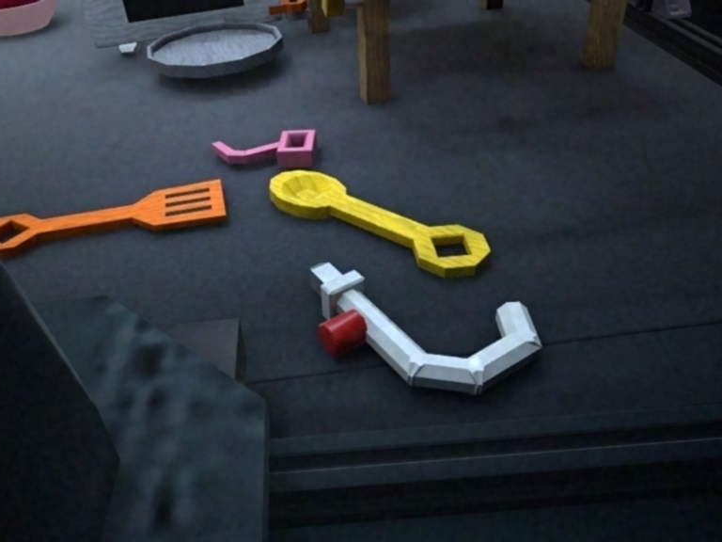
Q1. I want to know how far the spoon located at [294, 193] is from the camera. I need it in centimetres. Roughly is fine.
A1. 35 cm.

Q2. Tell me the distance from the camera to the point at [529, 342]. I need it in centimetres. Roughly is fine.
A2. 23 cm.

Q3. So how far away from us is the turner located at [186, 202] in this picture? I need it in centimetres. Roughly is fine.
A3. 34 cm.

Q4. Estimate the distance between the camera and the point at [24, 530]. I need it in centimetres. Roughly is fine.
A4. 11 cm.

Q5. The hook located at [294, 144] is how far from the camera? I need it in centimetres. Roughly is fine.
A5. 39 cm.

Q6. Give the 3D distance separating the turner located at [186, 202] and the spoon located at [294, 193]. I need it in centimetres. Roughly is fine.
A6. 6 cm.

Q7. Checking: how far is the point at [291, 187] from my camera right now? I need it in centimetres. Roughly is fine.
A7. 35 cm.

